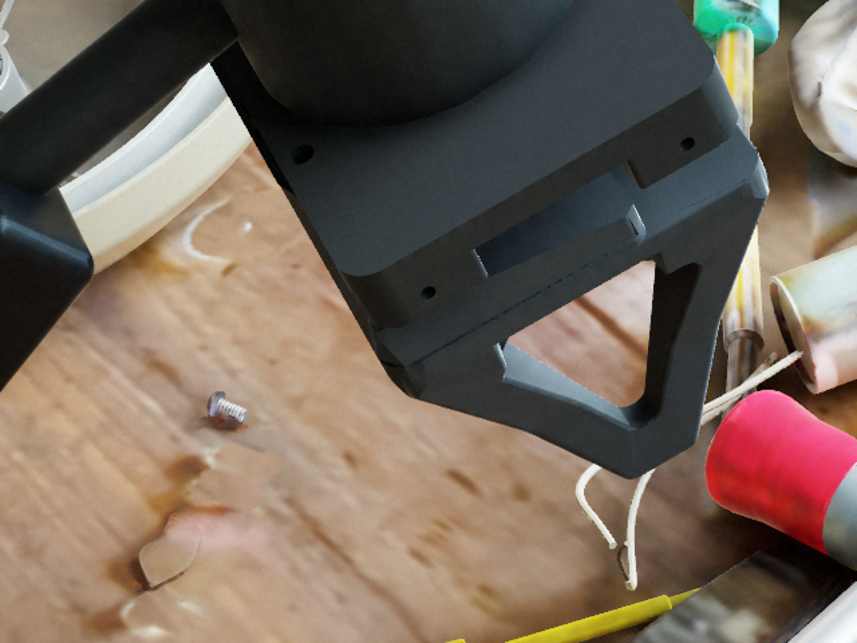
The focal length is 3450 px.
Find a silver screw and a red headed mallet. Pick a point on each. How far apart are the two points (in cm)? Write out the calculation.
Silver screw: at (217, 406), depth ≈ 75.3 cm
Red headed mallet: at (800, 492), depth ≈ 67.0 cm
Offset in the image plane ≈ 11.9 cm
Depth offset = 75.3 - 67.0 = 8.3 cm
Distance = √(offset in the image plane² + depth offset²) = √(11.9² + 8.3²) = 14.5 cm
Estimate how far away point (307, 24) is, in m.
0.517
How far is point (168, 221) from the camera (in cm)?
78.2
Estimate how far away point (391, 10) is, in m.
0.513
